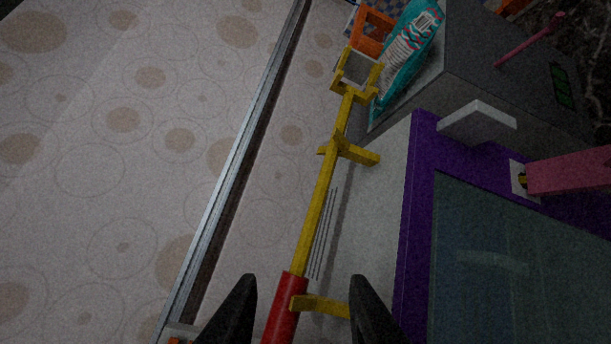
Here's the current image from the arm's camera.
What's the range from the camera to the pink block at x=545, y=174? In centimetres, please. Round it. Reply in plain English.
The pink block at x=545, y=174 sits about 17 cm away.
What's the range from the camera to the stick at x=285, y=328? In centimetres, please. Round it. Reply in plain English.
The stick at x=285, y=328 sits about 14 cm away.
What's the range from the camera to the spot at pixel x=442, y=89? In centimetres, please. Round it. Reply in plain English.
The spot at pixel x=442, y=89 sits about 23 cm away.
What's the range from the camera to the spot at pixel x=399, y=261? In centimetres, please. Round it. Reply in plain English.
The spot at pixel x=399, y=261 sits about 13 cm away.
